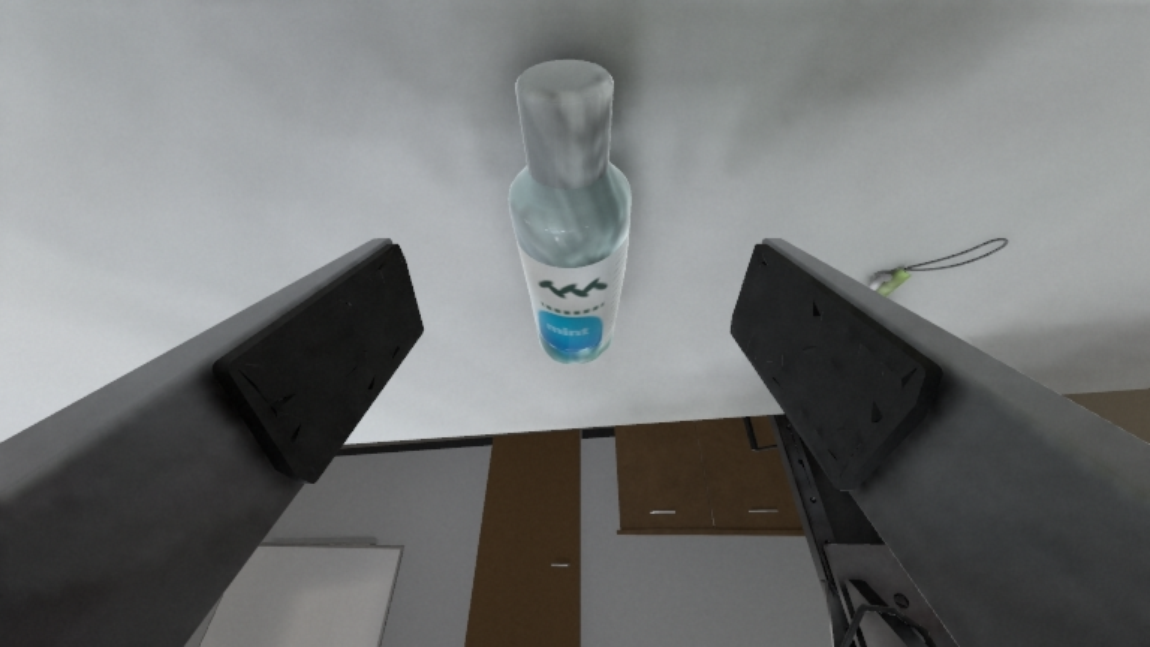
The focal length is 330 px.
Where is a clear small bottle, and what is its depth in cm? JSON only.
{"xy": [577, 244], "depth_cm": 10.2}
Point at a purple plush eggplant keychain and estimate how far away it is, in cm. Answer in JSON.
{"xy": [881, 285], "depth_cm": 17.0}
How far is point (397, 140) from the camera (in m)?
0.115
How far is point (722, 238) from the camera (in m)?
0.152
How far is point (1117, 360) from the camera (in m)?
0.249
